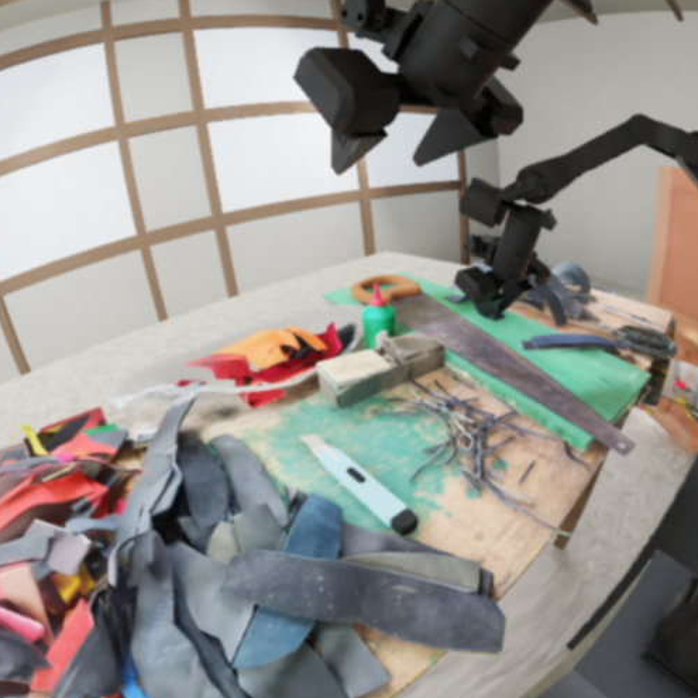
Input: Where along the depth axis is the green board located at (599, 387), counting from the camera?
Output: 0.451 meters.
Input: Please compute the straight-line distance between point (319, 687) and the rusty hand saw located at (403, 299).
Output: 0.685 meters.
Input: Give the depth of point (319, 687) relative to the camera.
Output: 0.179 meters.
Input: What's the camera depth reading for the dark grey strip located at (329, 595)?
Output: 0.235 meters.
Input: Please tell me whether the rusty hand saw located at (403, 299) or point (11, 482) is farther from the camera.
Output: The rusty hand saw located at (403, 299).
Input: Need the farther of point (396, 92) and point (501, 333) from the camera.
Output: Point (501, 333).
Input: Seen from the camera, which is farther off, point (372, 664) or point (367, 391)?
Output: Point (367, 391).
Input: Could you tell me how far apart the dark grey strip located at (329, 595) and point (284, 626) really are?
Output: 0.038 meters.
